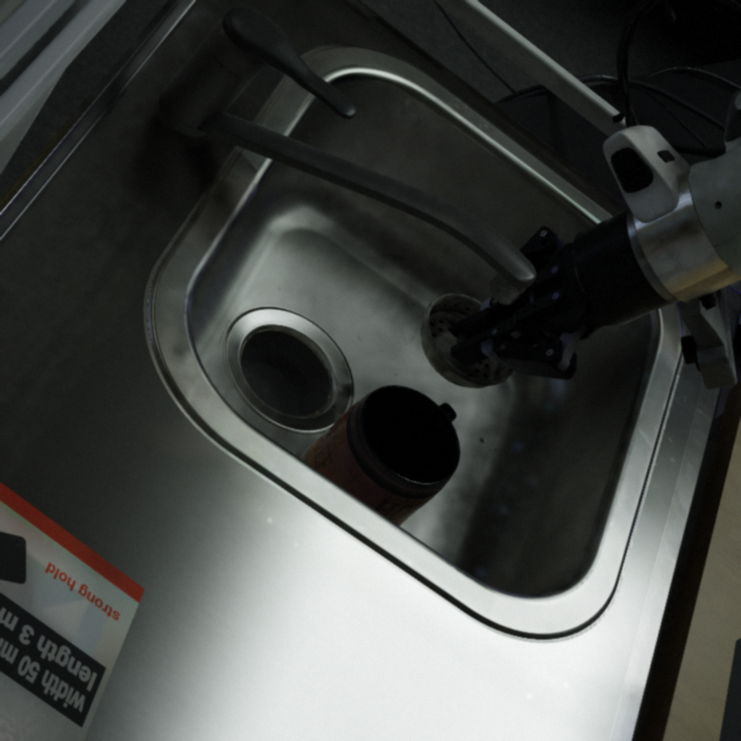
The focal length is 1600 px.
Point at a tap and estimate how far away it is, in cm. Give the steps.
Location: (189, 100)
Edge pixels: (185, 61), (232, 103)
Size in the image = √((232 - 185)² + (103 - 61)²) = 63 px
Real size ≈ 4.4 cm
Depth = focal length · real size / size in the image = 1600 · 4.4 / 63 = 111.7 cm
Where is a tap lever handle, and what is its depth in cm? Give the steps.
Location: (255, 35)
Edge pixels: (226, 12), (356, 110)
Size in the image = √((356 - 226)² + (110 - 12)²) = 163 px
Real size ≈ 11.1 cm
Depth = focal length · real size / size in the image = 1600 · 11.1 / 163 = 109.0 cm
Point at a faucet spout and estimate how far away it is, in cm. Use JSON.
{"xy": [478, 231], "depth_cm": 106.0}
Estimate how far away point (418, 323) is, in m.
1.405
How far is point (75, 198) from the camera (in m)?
1.071
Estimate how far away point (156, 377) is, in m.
1.028
